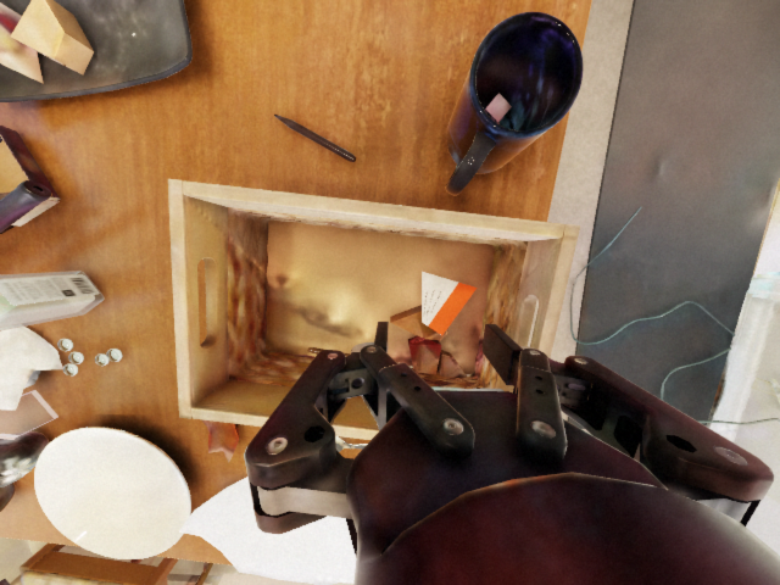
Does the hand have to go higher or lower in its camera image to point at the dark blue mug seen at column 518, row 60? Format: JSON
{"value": "up"}
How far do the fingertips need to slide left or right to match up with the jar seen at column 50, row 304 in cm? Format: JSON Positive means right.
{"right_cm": -40.7}
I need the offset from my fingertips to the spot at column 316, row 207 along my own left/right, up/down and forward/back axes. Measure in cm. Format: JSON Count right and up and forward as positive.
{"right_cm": -8.5, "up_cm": 8.6, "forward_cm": 2.6}
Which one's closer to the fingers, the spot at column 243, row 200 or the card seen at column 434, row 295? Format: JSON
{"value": "card seen at column 434, row 295"}
